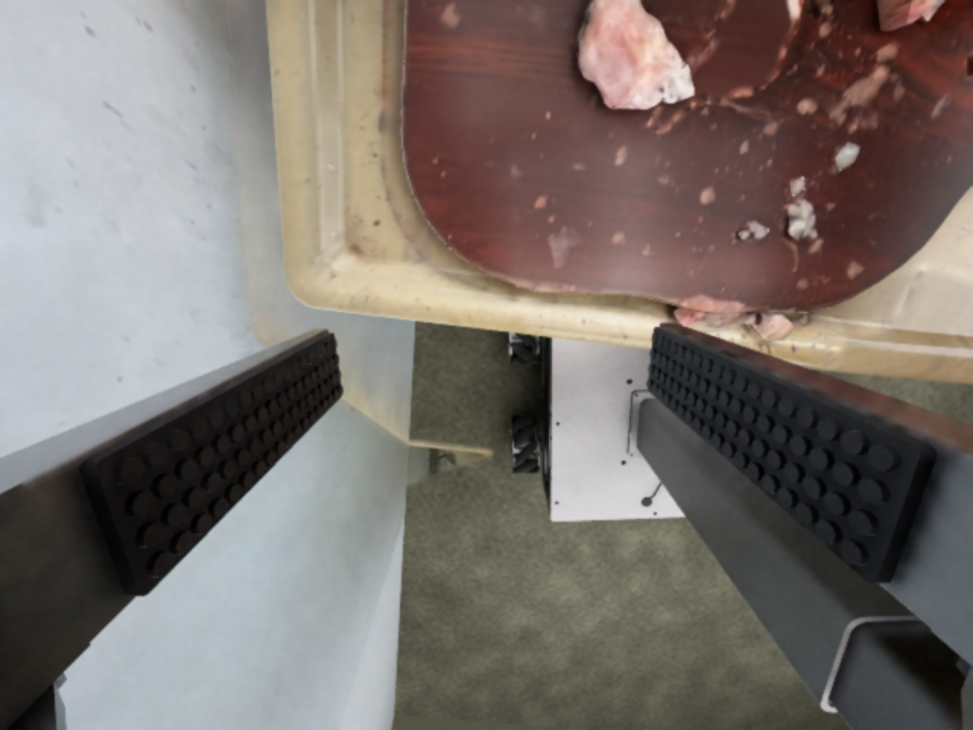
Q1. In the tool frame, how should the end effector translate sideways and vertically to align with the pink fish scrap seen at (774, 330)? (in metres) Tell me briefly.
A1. Go 0.194 metres right and 0.020 metres down.

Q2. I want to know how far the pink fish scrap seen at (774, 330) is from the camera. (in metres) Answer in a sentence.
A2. The camera is 0.260 metres from the pink fish scrap seen at (774, 330).

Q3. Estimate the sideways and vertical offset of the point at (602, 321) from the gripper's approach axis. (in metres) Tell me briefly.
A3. Shift 0.080 metres right and 0.016 metres down.

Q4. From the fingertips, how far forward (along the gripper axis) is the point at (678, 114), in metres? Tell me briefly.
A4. Approximately 0.121 metres.

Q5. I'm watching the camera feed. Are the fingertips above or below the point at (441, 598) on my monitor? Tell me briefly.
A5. In the picture, the fingertips are above the point at (441, 598).

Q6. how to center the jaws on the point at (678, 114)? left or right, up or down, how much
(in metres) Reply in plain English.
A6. 0.107 metres right and 0.106 metres up to line up with the point at (678, 114).

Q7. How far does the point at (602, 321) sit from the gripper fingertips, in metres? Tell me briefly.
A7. About 0.160 metres from the point at (602, 321).

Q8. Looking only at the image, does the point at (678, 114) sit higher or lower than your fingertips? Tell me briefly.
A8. The point at (678, 114) is higher in the image.

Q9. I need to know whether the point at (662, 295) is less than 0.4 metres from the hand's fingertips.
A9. Yes.

